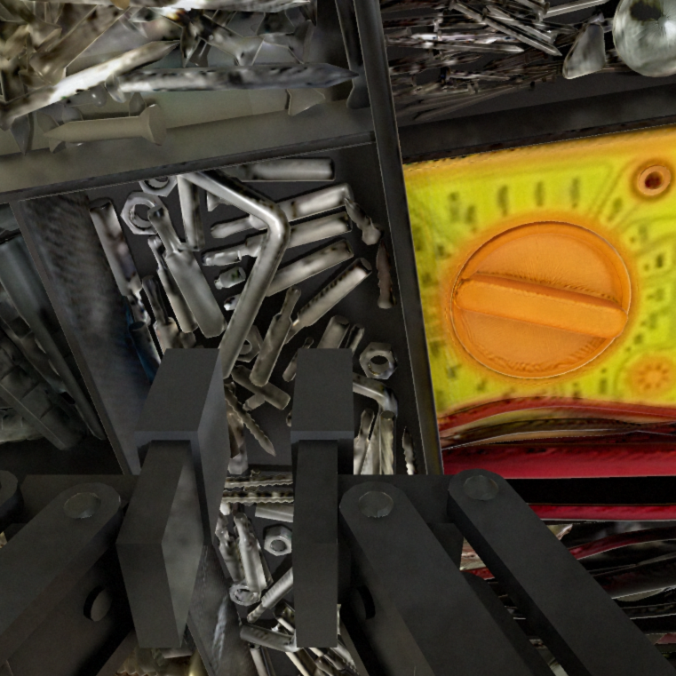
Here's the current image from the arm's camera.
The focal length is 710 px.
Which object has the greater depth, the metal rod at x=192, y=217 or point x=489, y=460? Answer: The farther one is point x=489, y=460.
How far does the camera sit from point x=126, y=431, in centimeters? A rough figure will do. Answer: Estimated at 13 cm.
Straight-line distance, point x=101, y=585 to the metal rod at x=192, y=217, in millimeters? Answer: I'd say 69 mm.
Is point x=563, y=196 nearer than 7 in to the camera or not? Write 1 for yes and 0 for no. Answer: 1
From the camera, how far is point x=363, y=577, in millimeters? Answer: 68 mm from the camera.
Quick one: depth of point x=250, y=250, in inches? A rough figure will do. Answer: Close to 5 in.
